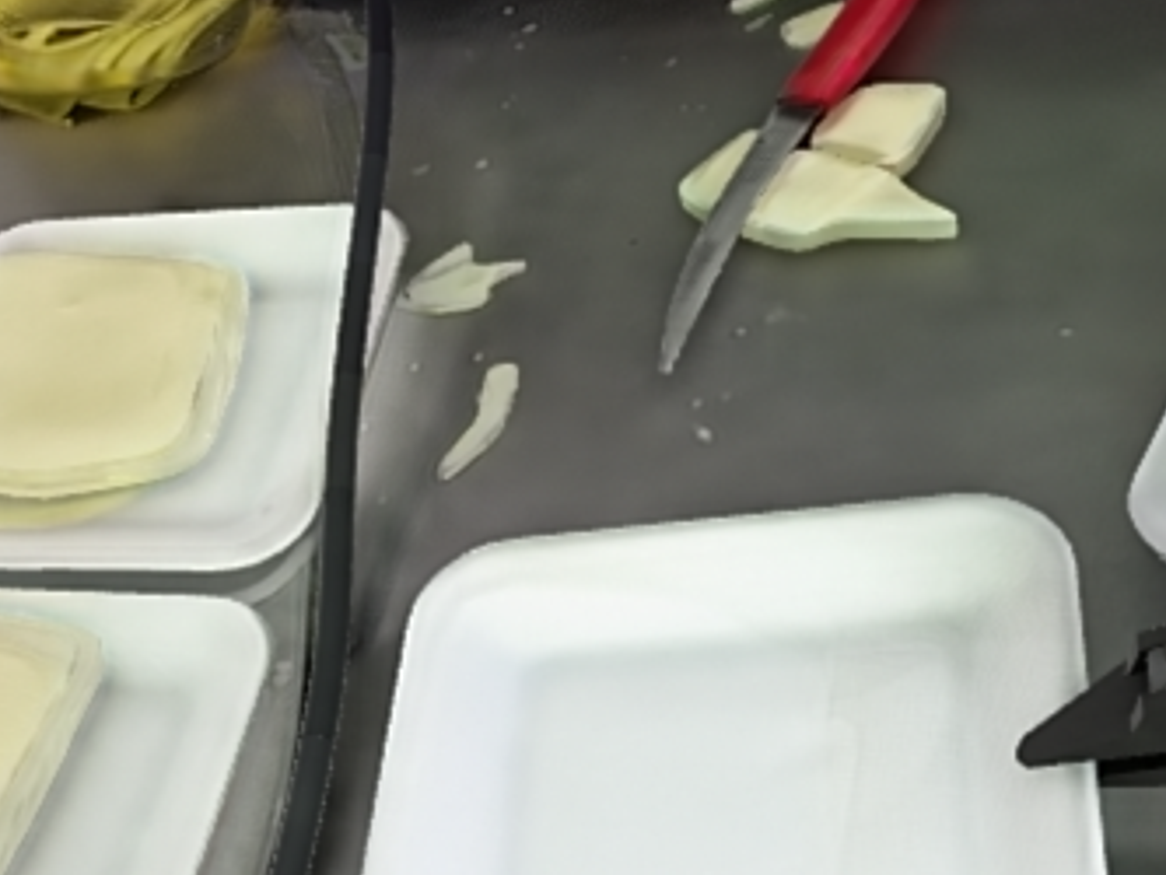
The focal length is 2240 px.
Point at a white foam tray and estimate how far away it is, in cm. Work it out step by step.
Location: (775, 848)
Edge pixels: (375, 815), (1099, 806)
Size in pixels = √((1099 − 375)² + (815 − 806)²) = 724 px
Actual size ≈ 15.0 cm
Depth = focal length × actual size ÷ size in pixels = 2240 × 15.0 ÷ 724 = 46.4 cm
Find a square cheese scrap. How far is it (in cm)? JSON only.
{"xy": [915, 117], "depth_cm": 64.1}
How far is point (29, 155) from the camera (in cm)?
77.0
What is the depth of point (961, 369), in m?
0.572
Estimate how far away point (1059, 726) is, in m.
0.447
